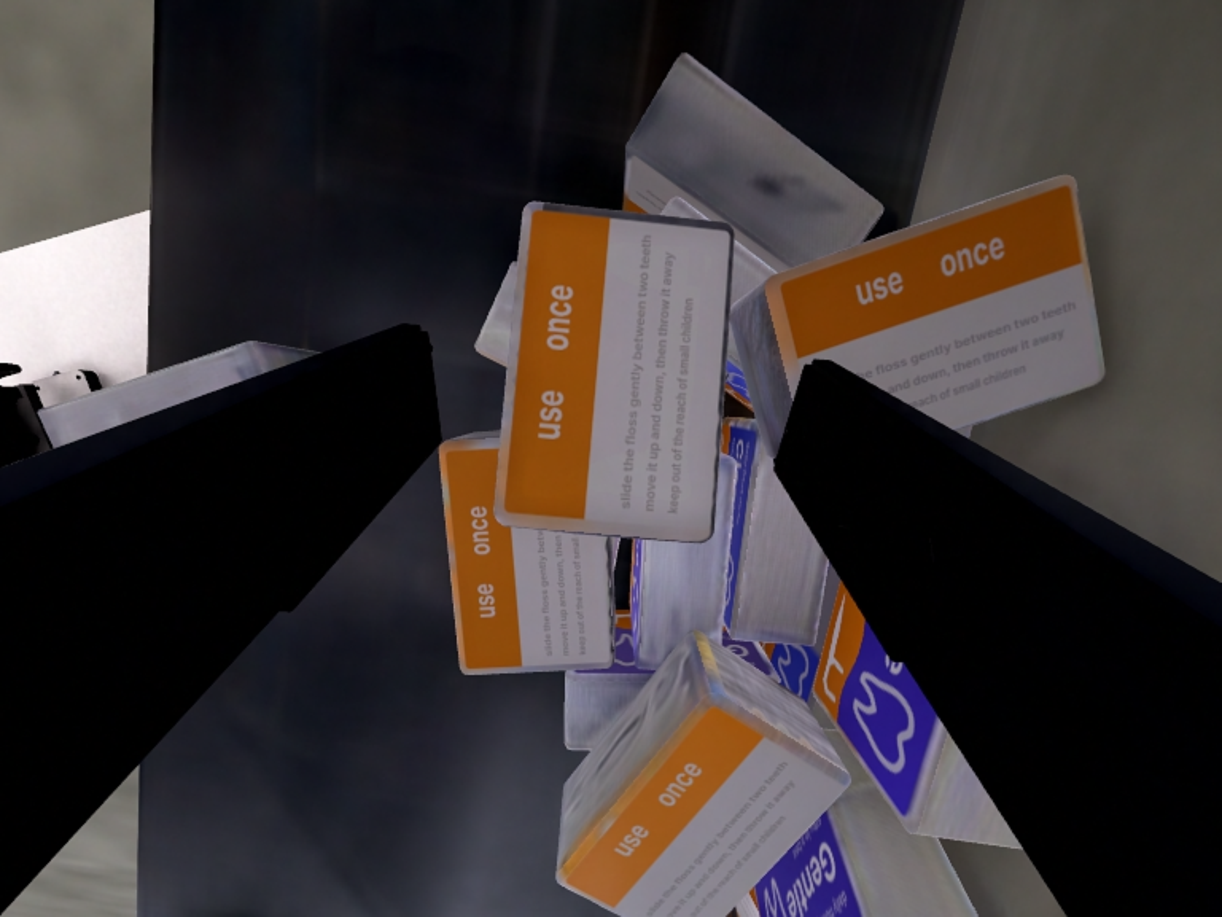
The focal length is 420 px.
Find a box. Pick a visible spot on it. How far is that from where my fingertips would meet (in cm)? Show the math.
Where the fingertips would meet: pixel (612, 403), depth ≈ 9.2 cm
Box: pixel (595, 370), depth ≈ 10.8 cm
Ahead = object depth - fingertip depth = 10.8 - 9.2 = 1.6 cm
Right of the fingertips ≈ -0.4 cm
Down from the fingertips ≈ -1.1 cm
Total distance = √(ahead² + right² + down²) = √(1.6² + (-0.4)² + (-1.1)²) = 2.0 cm
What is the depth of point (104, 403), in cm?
15.1
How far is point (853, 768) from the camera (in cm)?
14.8
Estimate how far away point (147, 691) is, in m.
0.04
